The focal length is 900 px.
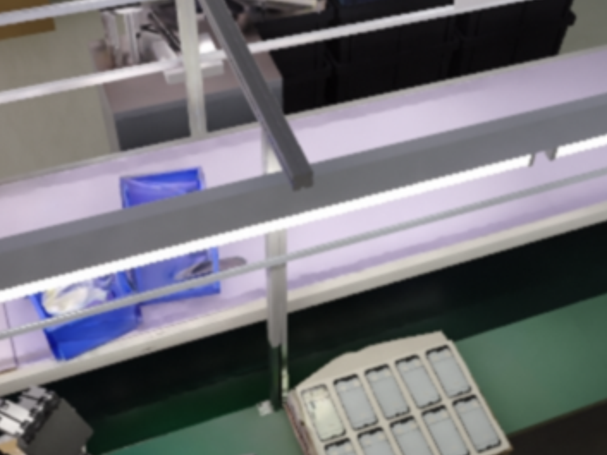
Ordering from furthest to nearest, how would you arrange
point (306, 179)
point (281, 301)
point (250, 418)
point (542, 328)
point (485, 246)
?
point (542, 328) > point (250, 418) > point (485, 246) > point (281, 301) > point (306, 179)

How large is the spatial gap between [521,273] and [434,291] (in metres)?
0.308

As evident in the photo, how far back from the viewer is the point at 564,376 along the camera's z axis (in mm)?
2645

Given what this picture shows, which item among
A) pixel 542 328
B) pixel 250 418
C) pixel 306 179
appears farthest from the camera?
pixel 542 328

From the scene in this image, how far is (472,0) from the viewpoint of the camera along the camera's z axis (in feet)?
8.795

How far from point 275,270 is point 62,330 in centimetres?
49.2

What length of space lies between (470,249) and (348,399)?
540 millimetres

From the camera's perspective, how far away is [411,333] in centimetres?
275.1

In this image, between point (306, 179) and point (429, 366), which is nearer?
point (306, 179)

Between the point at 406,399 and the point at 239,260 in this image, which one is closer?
the point at 239,260

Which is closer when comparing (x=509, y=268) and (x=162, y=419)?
(x=162, y=419)

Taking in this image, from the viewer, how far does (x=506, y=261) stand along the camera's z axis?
2948 mm

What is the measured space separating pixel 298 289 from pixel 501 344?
2.589 feet

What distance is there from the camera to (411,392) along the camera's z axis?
2.503 metres

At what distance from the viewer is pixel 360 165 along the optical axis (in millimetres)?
1706

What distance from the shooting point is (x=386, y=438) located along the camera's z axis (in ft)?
7.895

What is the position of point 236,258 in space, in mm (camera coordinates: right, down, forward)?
(-165, 77, 2242)

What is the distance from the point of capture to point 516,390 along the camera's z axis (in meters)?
2.613

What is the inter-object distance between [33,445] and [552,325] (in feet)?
5.340

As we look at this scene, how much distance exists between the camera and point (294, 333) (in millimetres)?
2749

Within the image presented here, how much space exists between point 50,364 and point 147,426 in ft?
1.627

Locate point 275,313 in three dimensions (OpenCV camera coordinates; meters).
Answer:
(-0.067, 0.211, 2.208)

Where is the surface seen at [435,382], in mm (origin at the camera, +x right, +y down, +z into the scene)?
(378, 442, 2530)
